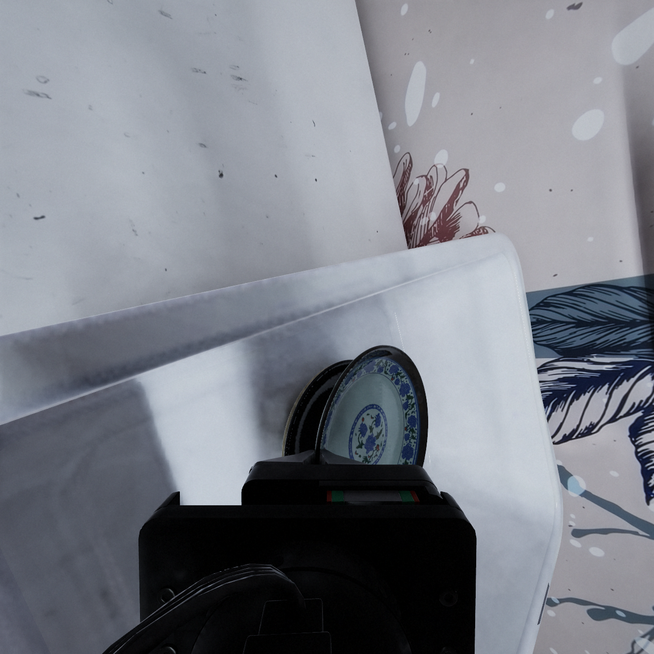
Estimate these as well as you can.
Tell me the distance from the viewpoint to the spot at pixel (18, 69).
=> approx. 16.6 cm
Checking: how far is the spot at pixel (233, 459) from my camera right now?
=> approx. 22.4 cm
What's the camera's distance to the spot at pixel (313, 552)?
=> approx. 7.9 cm
